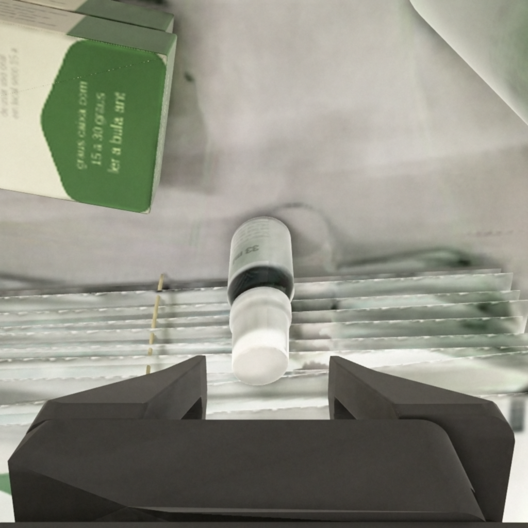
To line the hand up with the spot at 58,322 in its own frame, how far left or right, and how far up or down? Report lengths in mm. left 87 and down 16
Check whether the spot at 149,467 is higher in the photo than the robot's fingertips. Nope
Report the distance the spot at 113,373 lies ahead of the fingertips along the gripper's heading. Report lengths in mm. 39
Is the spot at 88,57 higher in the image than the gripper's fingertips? Yep
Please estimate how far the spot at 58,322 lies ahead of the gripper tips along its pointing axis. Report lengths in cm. 7.2
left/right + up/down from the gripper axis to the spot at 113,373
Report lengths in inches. left 2.2 and down 0.8
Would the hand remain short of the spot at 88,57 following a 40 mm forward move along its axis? Nope
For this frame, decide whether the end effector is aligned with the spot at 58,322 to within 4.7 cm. Nope
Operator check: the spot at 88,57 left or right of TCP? left
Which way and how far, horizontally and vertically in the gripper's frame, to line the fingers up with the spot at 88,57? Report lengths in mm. left 50 and up 89
